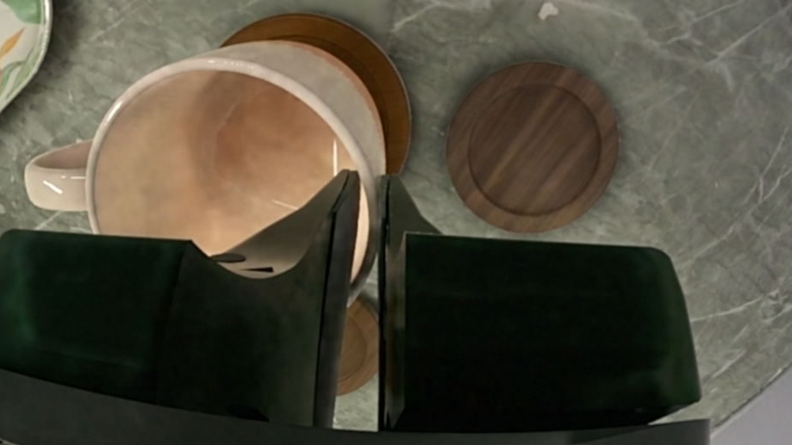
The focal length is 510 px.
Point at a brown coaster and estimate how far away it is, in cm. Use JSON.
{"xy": [523, 145], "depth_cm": 25.1}
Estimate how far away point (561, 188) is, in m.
0.259
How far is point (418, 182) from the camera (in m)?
0.266
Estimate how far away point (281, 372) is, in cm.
6.8
